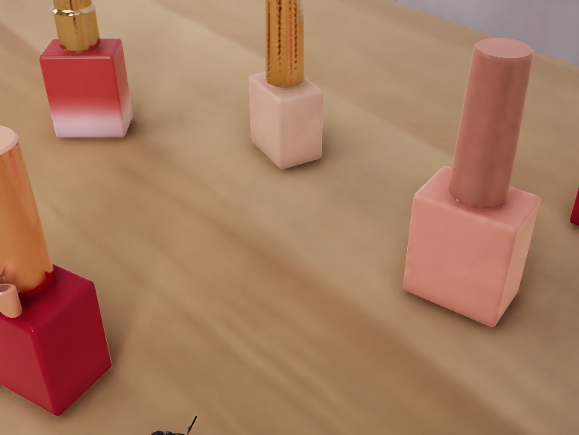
> Estimate how far from the lens the gradient bottle @ (77,106) is.
1) 537mm 2) 305mm 3) 947mm
2) 305mm
> which one is more distant the pale pink bottle @ (292,143) or the spot at pixel (418,44)
1) the pale pink bottle @ (292,143) 2) the spot at pixel (418,44)
2) the spot at pixel (418,44)
> Okay, the spot at pixel (252,143) versus the spot at pixel (277,420): which one's closer to the camera?
1) the spot at pixel (252,143) 2) the spot at pixel (277,420)
2) the spot at pixel (277,420)
